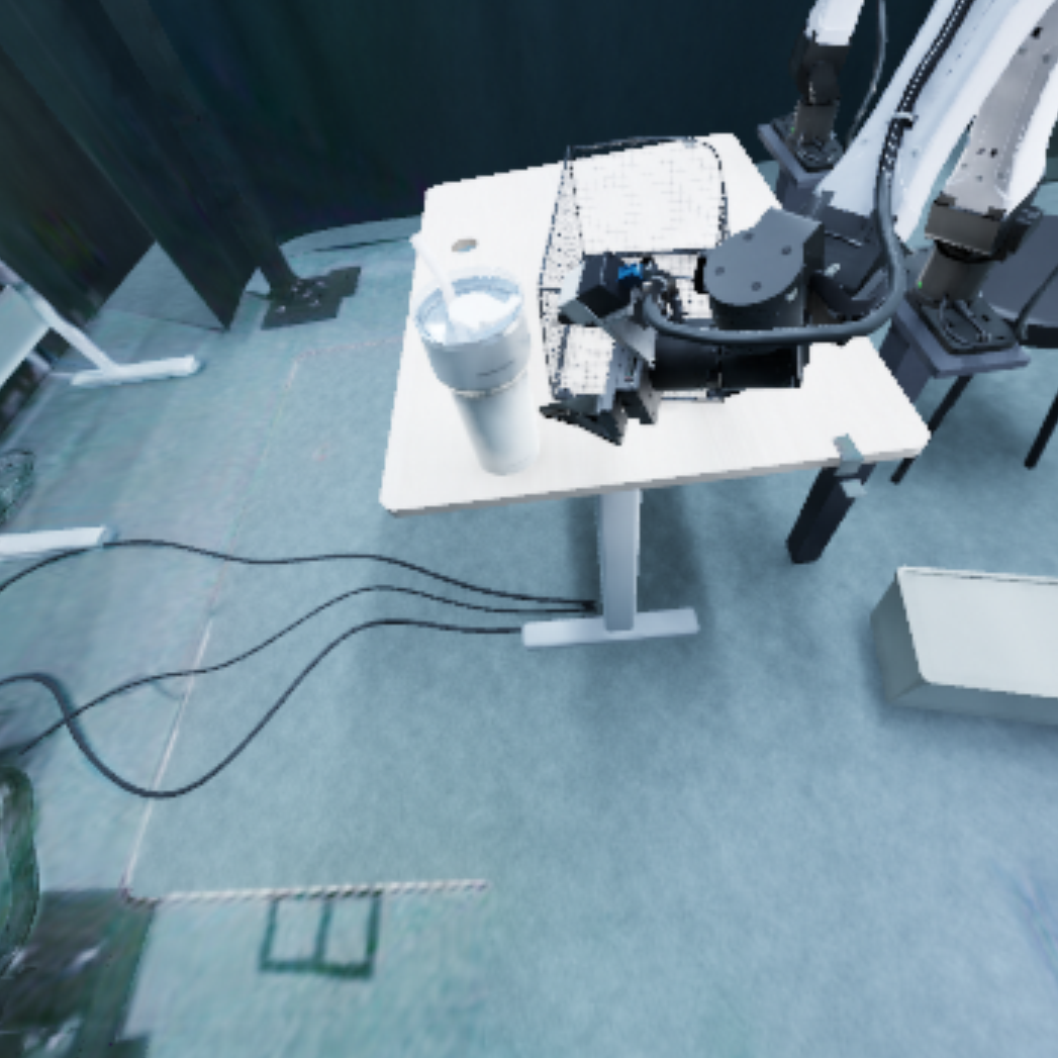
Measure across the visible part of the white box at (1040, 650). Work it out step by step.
Real size ≈ 23.5 cm
Opposite edges: (1035, 720), (1046, 576)
Size in pixels = √((1046 − 1035)² + (720 − 576)²) = 144 px
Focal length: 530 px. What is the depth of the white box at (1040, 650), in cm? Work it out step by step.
Depth = focal length × real size ÷ size in pixels = 530 × 23.5 ÷ 144 = 86.5 cm
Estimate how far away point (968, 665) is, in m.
0.819
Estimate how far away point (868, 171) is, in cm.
35.6
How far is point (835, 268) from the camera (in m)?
0.375
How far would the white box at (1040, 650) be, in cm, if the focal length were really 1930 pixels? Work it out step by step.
Depth = focal length × real size ÷ size in pixels = 1930 × 23.5 ÷ 144 = 315.0 cm
